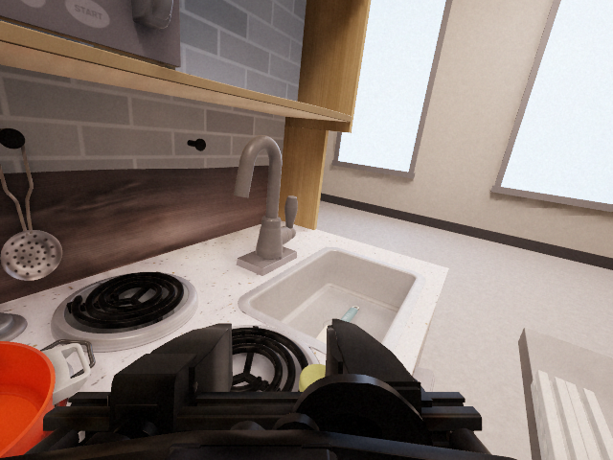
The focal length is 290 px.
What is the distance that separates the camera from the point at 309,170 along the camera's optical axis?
2.013 ft

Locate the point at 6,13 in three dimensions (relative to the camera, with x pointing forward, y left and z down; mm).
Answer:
(155, 162, -116)

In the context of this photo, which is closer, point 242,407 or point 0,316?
point 242,407

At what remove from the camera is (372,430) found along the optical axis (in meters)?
0.062

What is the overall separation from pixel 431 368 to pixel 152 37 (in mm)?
1279

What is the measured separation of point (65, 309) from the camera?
28.7 centimetres

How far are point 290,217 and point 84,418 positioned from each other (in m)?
0.419

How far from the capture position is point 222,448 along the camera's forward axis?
4.8 centimetres

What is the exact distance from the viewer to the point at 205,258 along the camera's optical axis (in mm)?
453

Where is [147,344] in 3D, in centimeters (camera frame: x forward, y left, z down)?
(26.9, 14.9, 10.7)

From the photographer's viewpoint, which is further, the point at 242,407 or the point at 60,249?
the point at 60,249

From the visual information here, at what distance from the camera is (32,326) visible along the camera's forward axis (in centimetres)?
27.5

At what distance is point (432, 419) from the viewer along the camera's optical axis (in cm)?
6.5

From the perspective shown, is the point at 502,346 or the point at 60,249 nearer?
the point at 60,249

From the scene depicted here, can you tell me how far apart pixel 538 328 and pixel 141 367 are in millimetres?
1914

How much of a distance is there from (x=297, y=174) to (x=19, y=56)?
471 millimetres

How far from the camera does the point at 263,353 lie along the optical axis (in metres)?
0.253
